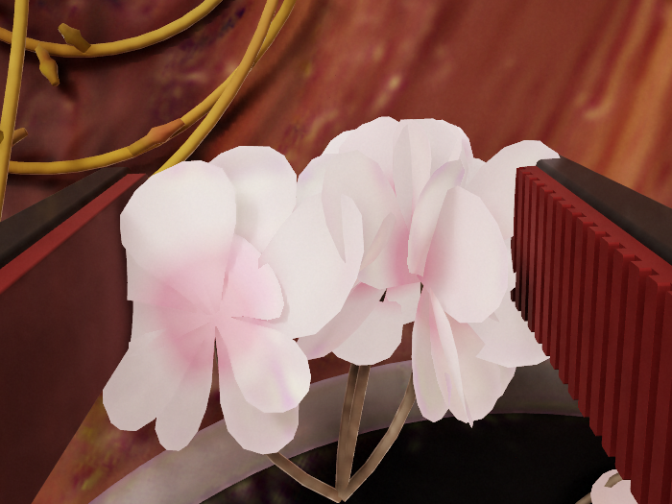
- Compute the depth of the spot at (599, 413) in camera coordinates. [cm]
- Estimated at 8.2 cm.
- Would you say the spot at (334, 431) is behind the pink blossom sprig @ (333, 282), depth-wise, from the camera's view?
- Yes
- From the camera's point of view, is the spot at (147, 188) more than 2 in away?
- Yes
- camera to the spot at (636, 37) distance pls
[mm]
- 202 mm, roughly.
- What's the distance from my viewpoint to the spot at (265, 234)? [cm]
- It's roughly 10.9 cm from the lens.
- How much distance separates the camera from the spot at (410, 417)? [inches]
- The spot at (410, 417) sits about 7.2 in away.
